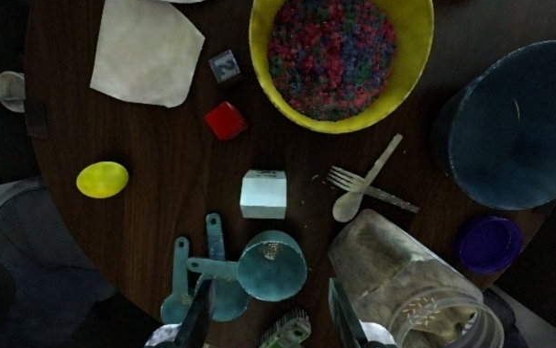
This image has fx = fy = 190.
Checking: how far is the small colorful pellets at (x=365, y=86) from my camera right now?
22 centimeters

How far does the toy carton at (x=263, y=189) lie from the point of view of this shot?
22 centimeters

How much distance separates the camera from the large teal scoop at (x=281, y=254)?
30 centimeters

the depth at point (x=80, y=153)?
27 centimeters

